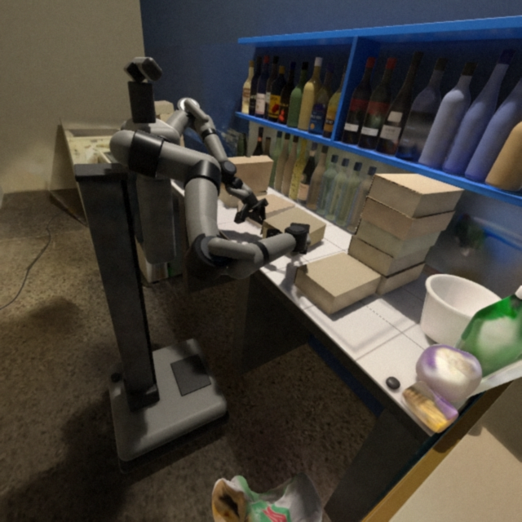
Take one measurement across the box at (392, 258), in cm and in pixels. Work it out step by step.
Physical size ~ 24.1 cm
Edge pixels: (347, 251), (418, 263)
Size in the image = sqrt((418 - 347)**2 + (263 - 251)**2) = 72 px
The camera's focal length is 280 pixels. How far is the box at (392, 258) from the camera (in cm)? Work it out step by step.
Distance = focal length * physical size / size in the image = 280 * 24.1 / 72 = 93.7 cm
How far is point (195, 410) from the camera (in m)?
1.26
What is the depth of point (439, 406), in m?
0.57
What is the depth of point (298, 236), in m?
0.74
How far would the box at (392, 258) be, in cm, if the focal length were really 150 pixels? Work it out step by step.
Distance = focal length * physical size / size in the image = 150 * 24.1 / 72 = 50.2 cm
